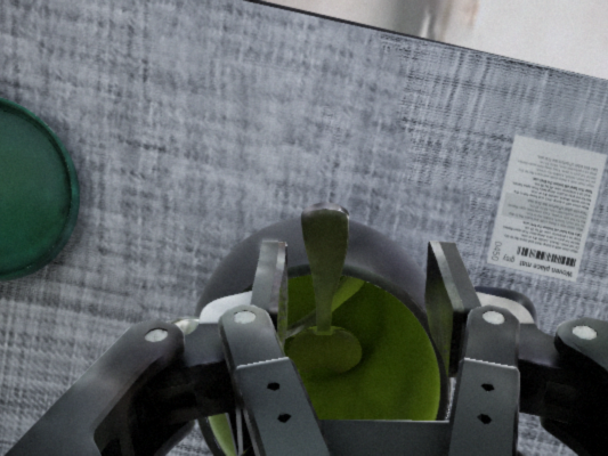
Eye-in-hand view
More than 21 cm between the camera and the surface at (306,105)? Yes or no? yes
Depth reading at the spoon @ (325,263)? approximately 21.5 cm
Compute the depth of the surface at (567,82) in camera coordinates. approximately 32.8 cm
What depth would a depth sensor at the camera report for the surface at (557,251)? approximately 33.8 cm
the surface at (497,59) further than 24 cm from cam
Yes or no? yes
